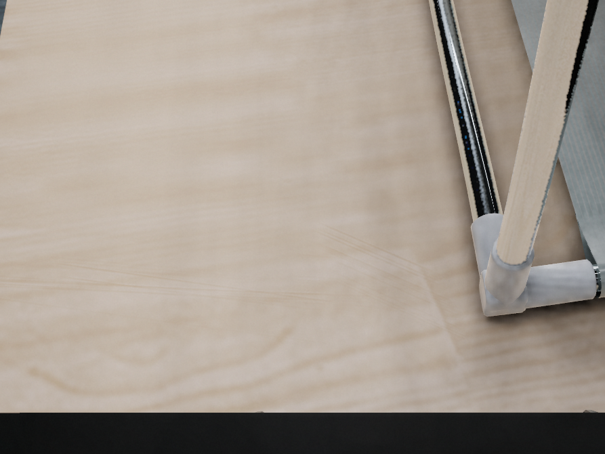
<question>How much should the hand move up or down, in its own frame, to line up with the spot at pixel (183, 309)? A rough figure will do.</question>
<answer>down by 3 in</answer>
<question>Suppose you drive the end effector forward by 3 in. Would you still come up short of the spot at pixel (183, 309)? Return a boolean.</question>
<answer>true</answer>
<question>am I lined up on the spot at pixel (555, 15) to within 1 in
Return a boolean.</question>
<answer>false</answer>
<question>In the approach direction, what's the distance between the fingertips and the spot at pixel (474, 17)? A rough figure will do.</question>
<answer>9 in</answer>
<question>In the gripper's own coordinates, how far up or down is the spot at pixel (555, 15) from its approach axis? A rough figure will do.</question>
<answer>up by 2 in</answer>
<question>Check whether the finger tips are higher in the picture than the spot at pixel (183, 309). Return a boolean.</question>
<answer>false</answer>
